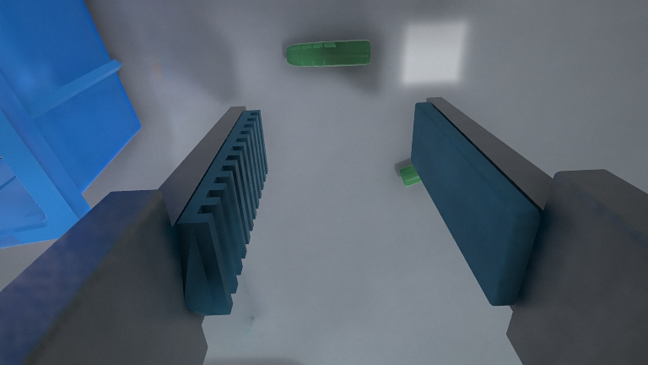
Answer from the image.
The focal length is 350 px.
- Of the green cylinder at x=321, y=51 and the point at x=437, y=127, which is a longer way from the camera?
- The green cylinder at x=321, y=51, it's more distant.
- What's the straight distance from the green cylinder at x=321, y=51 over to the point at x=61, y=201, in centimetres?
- The distance is about 7.3 centimetres.
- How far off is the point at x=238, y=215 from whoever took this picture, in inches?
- Depth: 2.3 inches.
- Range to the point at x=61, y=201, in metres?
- Looks like 0.075 metres.
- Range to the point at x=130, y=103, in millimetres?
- Roughly 113 millimetres.
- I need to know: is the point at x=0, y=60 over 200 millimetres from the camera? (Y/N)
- N
